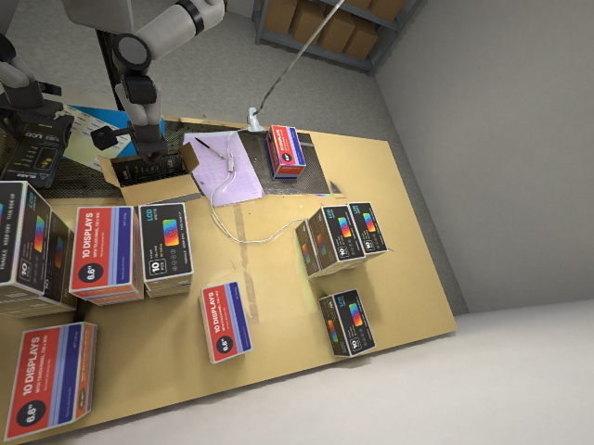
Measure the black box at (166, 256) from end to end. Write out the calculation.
True size ≈ 19.1 cm
Opposite edges: (163, 204), (169, 287)
Size in pixels = √((169 − 163)² + (287 − 204)²) = 83 px
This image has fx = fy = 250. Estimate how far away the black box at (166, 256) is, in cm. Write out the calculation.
Distance from the camera = focal length × true size / size in pixels = 250 × 19.1 / 83 = 57.5 cm
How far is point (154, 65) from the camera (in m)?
1.923
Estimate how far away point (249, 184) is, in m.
0.913
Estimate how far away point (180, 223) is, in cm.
57.8
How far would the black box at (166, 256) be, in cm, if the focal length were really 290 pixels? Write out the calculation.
Distance from the camera = focal length × true size / size in pixels = 290 × 19.1 / 83 = 66.7 cm
